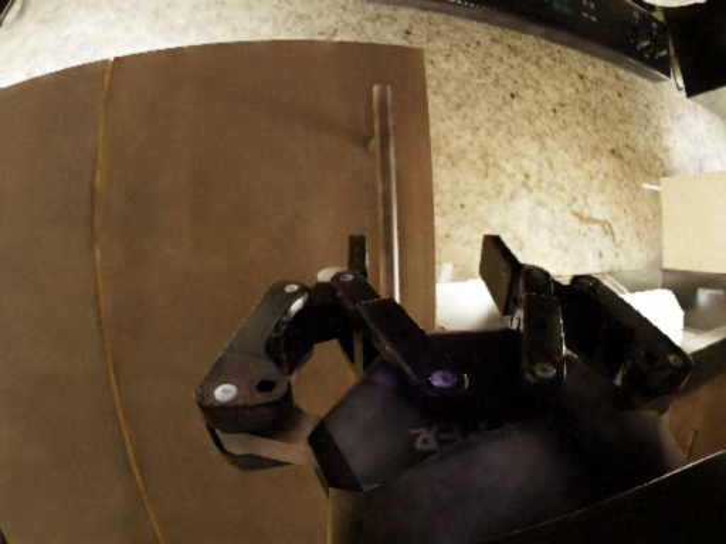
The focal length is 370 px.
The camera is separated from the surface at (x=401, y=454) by 6.7 centimeters.
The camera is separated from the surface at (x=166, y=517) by 24.3 centimeters.
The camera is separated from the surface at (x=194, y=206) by 23.5 centimeters.
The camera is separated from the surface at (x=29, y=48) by 40.9 centimeters.
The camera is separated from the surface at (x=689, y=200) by 61.5 centimeters.
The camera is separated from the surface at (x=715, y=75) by 54.0 centimeters.
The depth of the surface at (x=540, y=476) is 3.7 centimeters.
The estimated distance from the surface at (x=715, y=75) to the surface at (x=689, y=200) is 37.4 centimeters.
